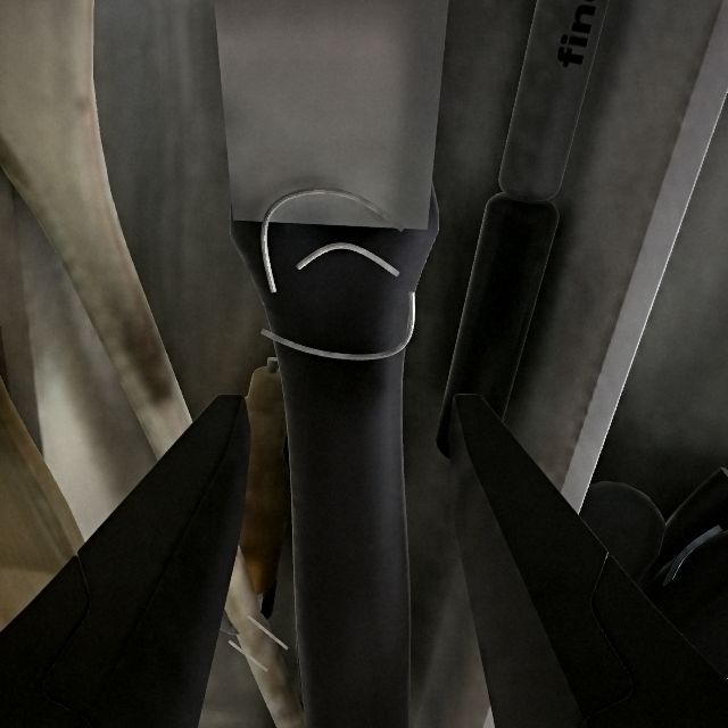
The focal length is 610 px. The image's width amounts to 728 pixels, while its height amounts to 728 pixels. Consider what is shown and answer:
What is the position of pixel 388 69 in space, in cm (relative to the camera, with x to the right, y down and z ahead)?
(0.3, -3.6, 7.4)

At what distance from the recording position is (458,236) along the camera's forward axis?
0.432 ft

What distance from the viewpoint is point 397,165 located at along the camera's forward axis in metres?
0.08

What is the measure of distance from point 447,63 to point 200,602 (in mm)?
104

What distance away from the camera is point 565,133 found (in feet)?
0.34

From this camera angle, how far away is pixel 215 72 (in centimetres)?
12.0

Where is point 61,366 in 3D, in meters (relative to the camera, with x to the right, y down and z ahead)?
(-0.053, 0.001, 0.108)

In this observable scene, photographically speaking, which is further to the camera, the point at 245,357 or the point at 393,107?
the point at 245,357

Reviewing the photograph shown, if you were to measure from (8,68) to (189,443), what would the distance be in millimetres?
49

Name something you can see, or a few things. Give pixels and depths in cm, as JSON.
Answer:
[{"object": "black-handled utensil", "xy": [339, 253], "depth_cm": 9.2}]

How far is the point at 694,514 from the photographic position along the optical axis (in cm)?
14.3

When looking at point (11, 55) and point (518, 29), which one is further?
point (518, 29)

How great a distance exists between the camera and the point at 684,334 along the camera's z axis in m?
0.14

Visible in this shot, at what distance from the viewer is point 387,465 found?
0.12 meters

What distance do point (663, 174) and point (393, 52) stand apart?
0.134 feet

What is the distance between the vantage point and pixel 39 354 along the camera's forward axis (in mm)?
101

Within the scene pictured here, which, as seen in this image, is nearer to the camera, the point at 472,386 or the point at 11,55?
the point at 11,55

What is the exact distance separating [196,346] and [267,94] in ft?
0.27
